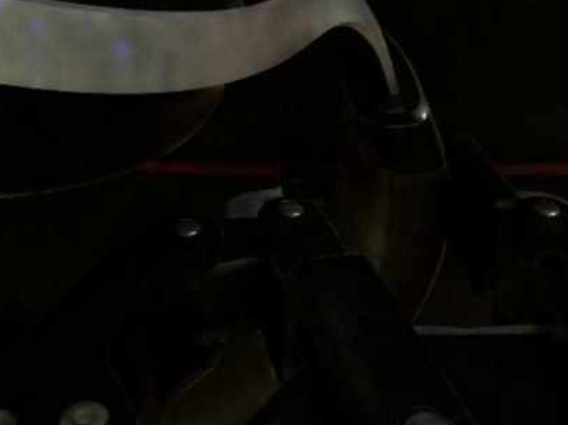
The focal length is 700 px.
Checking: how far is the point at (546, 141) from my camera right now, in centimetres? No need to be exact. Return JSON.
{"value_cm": 21}

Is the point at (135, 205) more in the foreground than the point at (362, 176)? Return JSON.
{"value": false}

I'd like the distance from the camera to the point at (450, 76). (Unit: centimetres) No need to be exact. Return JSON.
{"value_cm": 19}

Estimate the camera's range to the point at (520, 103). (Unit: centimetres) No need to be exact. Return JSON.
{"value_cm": 20}

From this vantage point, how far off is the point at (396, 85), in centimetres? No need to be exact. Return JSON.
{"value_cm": 14}

